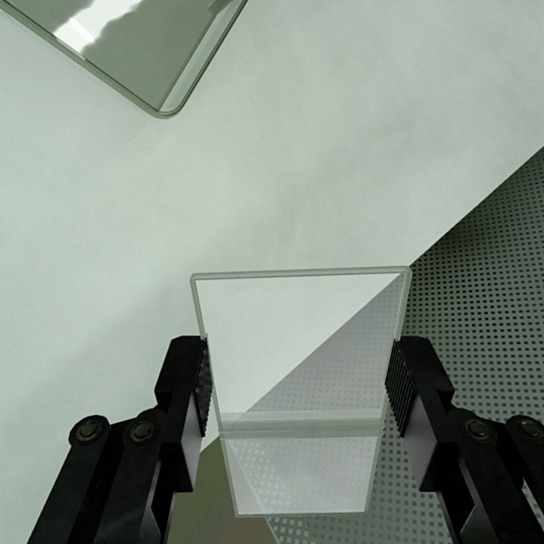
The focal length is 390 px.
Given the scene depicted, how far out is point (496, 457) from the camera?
0.231 ft

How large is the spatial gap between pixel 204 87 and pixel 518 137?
19.8cm

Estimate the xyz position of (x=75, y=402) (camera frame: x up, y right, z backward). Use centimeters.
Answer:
(-6.2, -9.3, -18.6)

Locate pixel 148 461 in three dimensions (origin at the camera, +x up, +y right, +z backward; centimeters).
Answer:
(-3.4, -2.2, -6.9)

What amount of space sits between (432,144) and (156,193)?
152 mm

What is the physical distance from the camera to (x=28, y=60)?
0.456 feet

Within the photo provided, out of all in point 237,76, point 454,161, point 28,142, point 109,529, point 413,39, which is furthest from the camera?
point 454,161

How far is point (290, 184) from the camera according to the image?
7.59 inches

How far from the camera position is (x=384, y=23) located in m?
0.18

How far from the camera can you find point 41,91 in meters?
0.14

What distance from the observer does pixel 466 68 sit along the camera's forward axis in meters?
0.21

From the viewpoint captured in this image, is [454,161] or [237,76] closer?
[237,76]

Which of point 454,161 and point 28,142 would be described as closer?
point 28,142

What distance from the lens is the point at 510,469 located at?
7.5 centimetres

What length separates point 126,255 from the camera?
6.83 inches

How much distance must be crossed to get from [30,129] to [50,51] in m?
0.03

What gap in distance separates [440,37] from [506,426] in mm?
198
